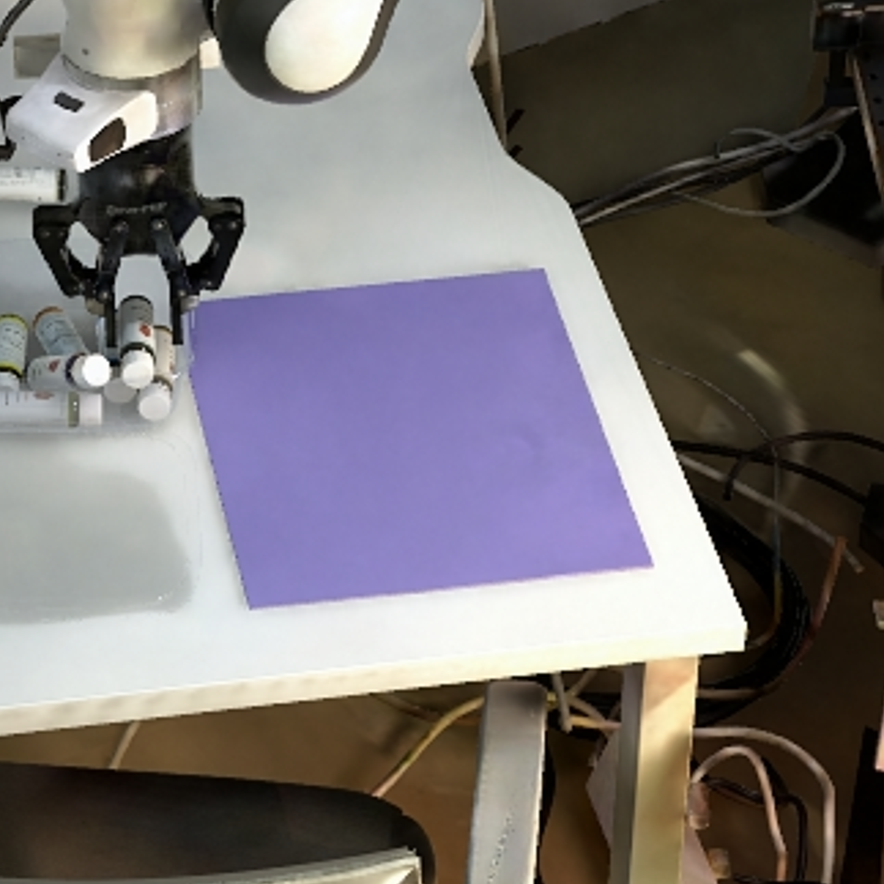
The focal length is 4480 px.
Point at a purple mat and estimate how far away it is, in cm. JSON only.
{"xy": [321, 420], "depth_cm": 293.3}
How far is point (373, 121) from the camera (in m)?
3.221
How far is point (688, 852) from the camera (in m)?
3.593
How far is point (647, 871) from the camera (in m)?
2.910
